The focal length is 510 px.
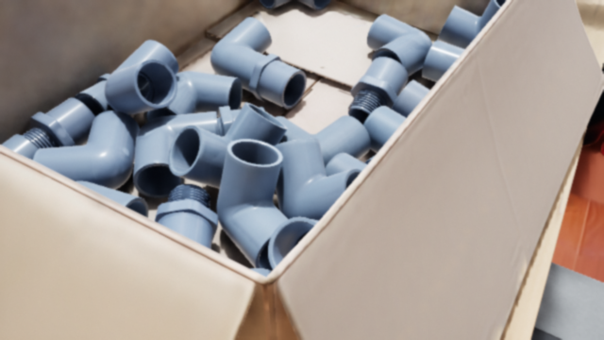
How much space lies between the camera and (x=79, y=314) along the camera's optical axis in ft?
0.471

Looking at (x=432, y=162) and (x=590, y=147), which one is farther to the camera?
(x=590, y=147)

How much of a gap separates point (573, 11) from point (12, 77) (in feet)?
1.099

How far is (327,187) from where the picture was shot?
0.225 meters

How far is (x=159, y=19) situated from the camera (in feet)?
1.121

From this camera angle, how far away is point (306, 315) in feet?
0.435

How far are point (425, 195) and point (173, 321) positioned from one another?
0.097 meters

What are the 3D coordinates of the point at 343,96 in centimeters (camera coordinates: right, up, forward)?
(2.8, 4.9, 34.2)

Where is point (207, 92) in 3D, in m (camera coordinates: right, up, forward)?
(-0.058, 0.047, 0.307)

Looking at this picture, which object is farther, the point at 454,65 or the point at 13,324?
the point at 454,65

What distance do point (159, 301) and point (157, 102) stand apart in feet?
0.563

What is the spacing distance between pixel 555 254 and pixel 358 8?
2.466 ft

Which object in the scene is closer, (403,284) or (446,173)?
(403,284)

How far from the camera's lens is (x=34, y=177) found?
153 mm

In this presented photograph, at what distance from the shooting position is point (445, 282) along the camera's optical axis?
0.187 metres

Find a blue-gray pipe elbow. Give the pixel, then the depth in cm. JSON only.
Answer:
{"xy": [236, 45], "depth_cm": 33.8}

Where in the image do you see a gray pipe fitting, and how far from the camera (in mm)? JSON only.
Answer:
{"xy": [273, 73], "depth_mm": 316}

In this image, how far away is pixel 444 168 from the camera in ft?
0.630

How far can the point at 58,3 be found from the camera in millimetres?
274
